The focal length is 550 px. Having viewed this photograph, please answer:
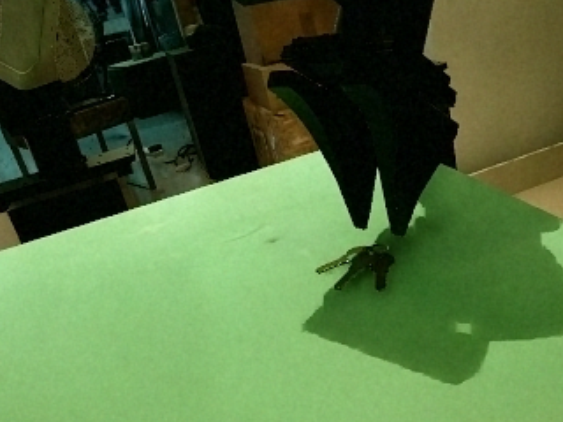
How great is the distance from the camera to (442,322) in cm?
29.5

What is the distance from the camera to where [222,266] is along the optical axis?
16.30 inches

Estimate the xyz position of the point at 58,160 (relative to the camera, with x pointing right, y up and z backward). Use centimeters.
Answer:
(-29.8, 6.8, -74.0)

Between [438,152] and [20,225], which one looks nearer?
[438,152]

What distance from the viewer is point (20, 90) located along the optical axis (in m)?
0.693

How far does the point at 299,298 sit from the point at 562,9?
1527 millimetres

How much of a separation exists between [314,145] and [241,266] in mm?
1544

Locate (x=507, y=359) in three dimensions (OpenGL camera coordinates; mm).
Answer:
(108, -71, -259)

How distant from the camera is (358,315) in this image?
0.319 metres

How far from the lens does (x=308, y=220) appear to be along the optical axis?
17.80 inches

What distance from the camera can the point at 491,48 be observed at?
58.26 inches

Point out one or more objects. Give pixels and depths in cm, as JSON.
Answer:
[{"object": "keys", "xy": [359, 254], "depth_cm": 37.3}]

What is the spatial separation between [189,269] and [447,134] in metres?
0.215

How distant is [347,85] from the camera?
282mm

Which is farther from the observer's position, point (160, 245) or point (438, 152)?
point (160, 245)

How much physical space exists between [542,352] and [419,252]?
120 millimetres

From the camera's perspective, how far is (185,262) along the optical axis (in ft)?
1.424
